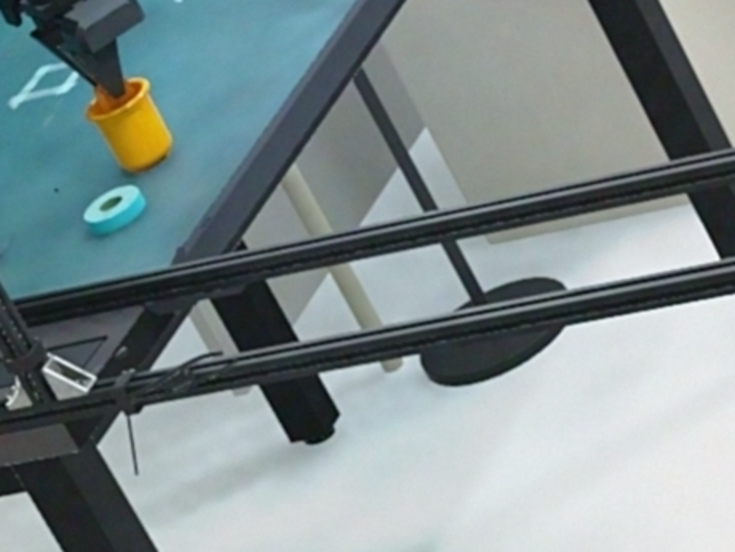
* **point (454, 21) vs point (481, 221) closest:** Point (481, 221).
* **depth of point (130, 117):** 3.96 m.
* **depth reading for the orange cup at pixel (136, 133):** 3.97 m.
